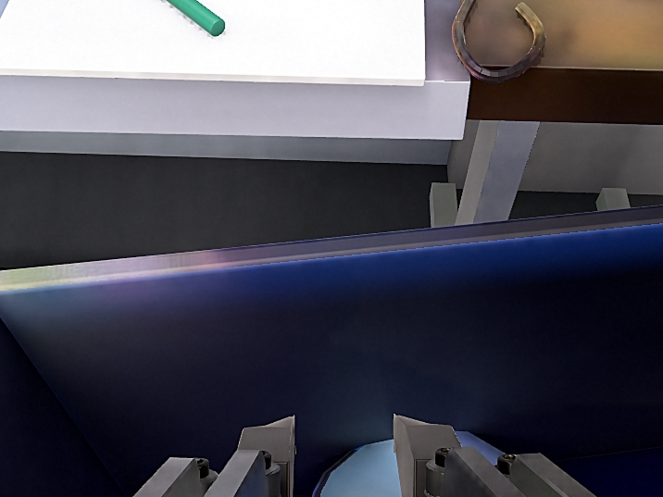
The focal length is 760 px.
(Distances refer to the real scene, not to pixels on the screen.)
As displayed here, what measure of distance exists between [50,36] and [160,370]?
0.18 meters

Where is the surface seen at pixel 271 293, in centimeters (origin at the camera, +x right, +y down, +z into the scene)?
(-2.9, 2.2, 37.2)

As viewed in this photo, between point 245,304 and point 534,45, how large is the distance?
0.19 m

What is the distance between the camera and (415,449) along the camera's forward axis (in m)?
0.18

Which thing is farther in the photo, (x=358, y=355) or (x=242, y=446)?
(x=358, y=355)

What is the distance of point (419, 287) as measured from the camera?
0.39m

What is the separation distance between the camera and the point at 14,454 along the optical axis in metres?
0.36

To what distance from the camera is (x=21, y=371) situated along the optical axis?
380mm

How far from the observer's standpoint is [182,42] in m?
0.35

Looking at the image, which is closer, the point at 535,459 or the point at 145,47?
the point at 535,459

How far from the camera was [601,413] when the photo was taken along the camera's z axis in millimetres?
576

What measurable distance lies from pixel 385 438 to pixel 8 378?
0.28 m

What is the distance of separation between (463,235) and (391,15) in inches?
4.43

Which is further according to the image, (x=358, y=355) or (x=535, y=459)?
(x=358, y=355)

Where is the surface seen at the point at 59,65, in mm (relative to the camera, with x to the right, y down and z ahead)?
(-122, -83, 344)

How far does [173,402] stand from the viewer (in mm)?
459

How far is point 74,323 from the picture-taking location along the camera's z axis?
0.37 metres
